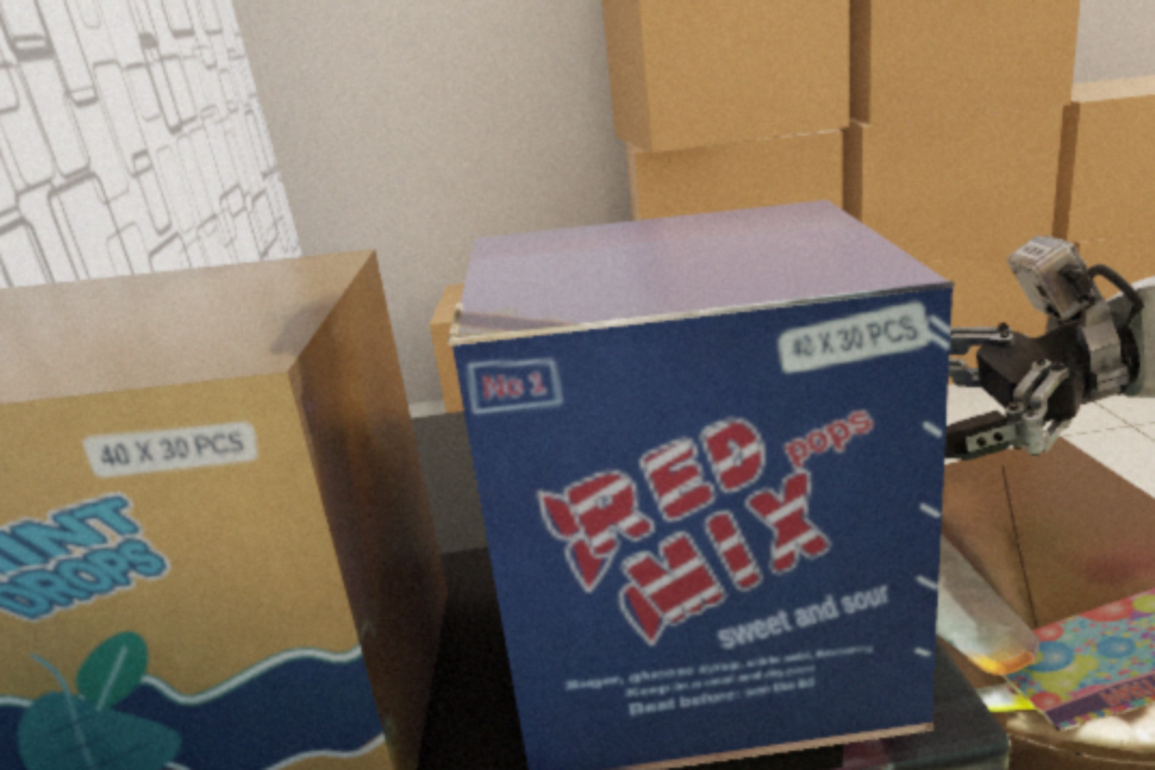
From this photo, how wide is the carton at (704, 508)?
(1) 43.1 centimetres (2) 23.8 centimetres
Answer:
(2)
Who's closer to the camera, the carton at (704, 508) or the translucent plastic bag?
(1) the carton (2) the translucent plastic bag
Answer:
(1)
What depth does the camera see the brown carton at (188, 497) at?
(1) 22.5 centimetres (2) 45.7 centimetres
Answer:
(2)
